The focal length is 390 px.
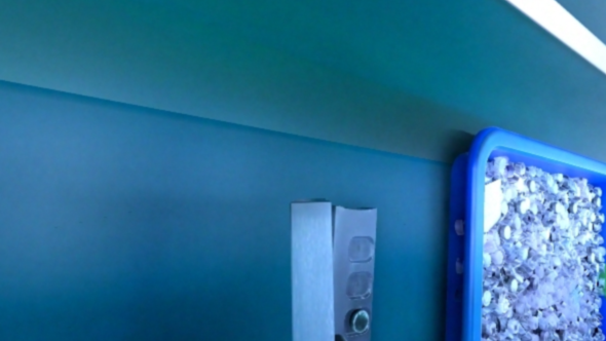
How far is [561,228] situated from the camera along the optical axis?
0.401 meters

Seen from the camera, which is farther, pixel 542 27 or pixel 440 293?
pixel 542 27

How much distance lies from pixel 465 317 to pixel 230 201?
17.6 centimetres

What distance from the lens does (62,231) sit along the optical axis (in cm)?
14.2

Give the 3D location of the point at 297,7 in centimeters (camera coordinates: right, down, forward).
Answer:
(-0.3, -8.9, 21.0)

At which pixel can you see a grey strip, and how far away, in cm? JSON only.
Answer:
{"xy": [308, 214], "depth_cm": 9.2}

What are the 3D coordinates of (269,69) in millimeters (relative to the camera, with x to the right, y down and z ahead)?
(-17, -52, 199)

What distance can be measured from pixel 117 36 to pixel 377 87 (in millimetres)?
153

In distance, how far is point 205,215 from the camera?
17.6cm

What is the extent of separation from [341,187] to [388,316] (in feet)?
0.305

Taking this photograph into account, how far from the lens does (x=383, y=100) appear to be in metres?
0.251

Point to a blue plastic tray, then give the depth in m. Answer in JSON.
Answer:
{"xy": [463, 206], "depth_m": 0.277}

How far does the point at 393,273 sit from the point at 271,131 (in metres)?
0.127

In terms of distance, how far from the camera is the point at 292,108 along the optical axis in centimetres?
20.7

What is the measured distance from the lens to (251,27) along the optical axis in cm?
19.3

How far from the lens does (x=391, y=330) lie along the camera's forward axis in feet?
0.820

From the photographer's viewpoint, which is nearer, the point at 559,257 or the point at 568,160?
the point at 568,160

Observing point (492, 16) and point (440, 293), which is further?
point (492, 16)

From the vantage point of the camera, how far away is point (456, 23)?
0.305 meters
